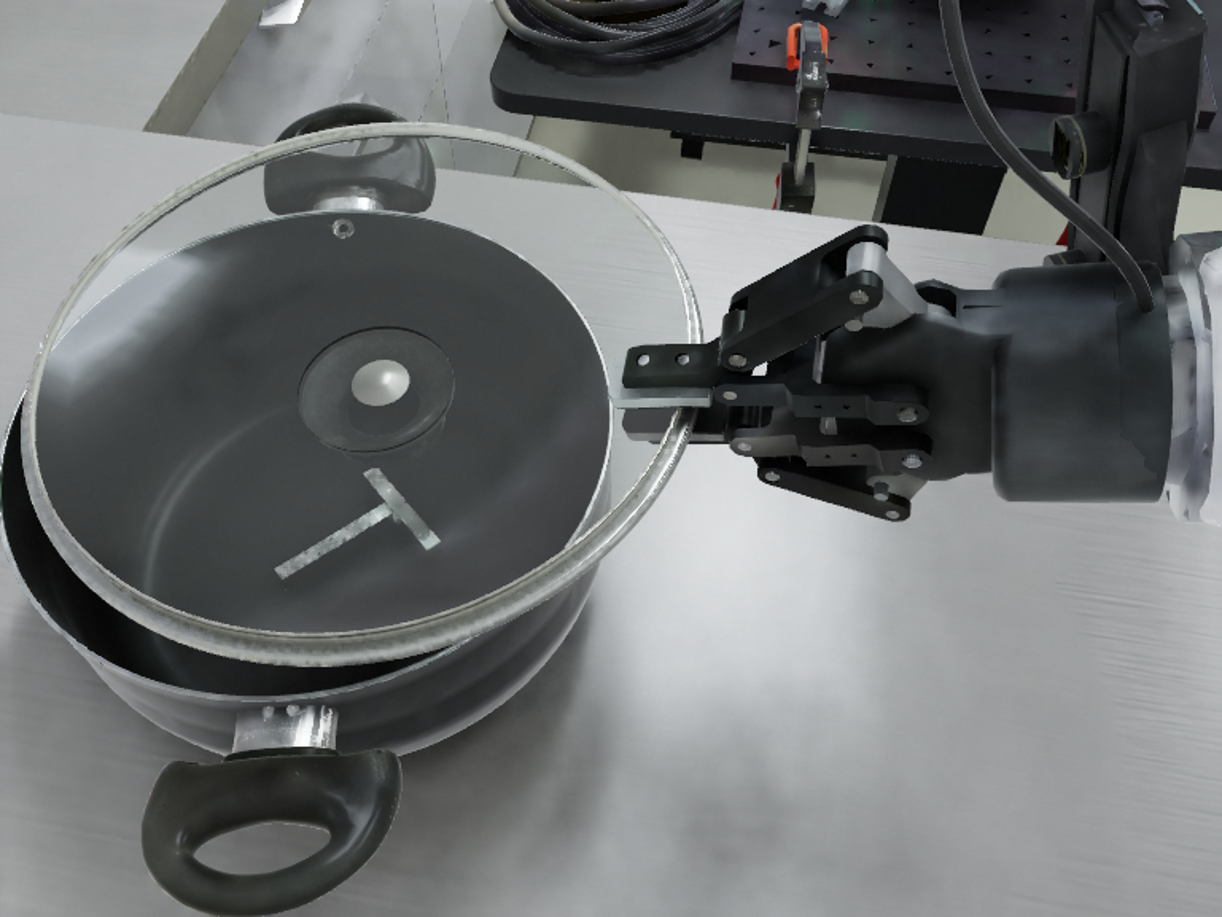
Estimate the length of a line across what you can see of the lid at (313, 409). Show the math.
Physical span ≈ 24.5 cm
Endpoints: (31, 504), (691, 284)
Span in the image = sqrt((691 - 31)^2 + (504 - 284)^2) = 696 px
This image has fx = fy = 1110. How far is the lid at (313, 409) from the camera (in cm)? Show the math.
Distance from the camera = focal length * physical span / span in the image = 1110 * 24.5 / 696 = 39.1 cm
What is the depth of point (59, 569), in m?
0.46
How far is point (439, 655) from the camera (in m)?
0.38
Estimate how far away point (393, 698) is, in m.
0.39
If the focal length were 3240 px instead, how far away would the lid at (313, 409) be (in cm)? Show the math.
Distance from the camera = focal length * physical span / span in the image = 3240 * 24.5 / 696 = 114.1 cm
